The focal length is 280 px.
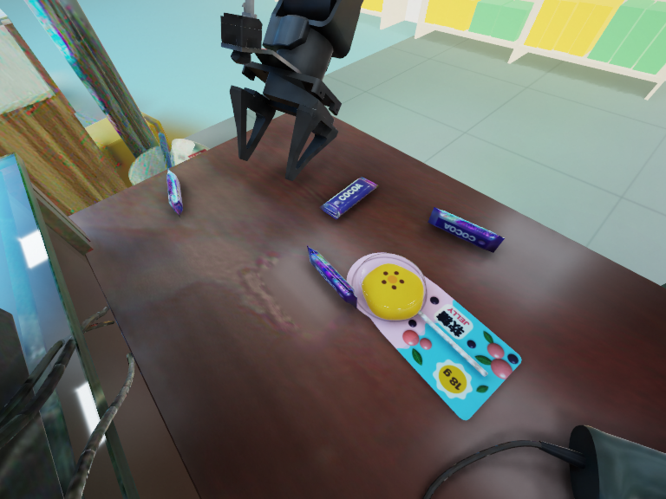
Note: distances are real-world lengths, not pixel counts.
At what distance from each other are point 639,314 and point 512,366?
0.134 m

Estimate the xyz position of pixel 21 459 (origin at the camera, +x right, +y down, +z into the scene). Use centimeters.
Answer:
(-11.4, 7.7, 9.3)

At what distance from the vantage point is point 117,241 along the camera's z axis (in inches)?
12.22

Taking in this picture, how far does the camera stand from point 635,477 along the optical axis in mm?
175

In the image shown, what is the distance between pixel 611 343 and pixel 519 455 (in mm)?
131

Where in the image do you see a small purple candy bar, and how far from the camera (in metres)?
(344, 204), 0.334 metres

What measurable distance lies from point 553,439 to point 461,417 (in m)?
0.061

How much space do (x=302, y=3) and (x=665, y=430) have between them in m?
0.462

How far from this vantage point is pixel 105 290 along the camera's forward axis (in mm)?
272

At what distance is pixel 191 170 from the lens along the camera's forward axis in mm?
390

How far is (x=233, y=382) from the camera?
0.740 feet

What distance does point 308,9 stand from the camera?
0.283 m

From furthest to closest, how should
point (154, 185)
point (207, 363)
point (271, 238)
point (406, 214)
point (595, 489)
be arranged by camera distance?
1. point (154, 185)
2. point (406, 214)
3. point (271, 238)
4. point (207, 363)
5. point (595, 489)

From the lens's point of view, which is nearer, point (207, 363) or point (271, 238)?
point (207, 363)

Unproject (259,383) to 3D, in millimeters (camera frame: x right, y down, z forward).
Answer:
(-62, 109, 226)

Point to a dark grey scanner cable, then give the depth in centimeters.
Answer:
(531,443), 19.8 centimeters

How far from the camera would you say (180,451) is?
0.196 m

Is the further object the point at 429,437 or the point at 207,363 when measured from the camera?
the point at 207,363

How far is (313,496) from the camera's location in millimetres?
187
